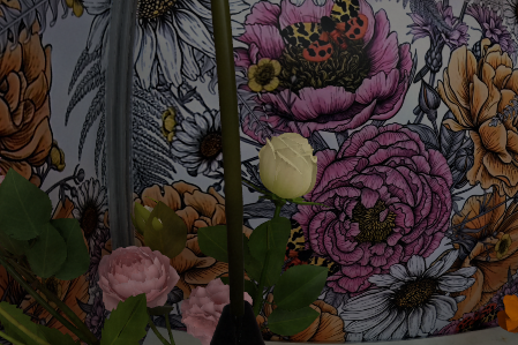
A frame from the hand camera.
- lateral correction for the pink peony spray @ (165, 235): left
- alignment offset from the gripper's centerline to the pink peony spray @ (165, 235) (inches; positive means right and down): (-2.8, +4.1)
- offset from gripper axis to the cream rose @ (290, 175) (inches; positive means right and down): (+1.7, +1.6)
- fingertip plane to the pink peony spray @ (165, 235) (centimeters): 16.8
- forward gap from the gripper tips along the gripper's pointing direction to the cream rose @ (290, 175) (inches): 6.6
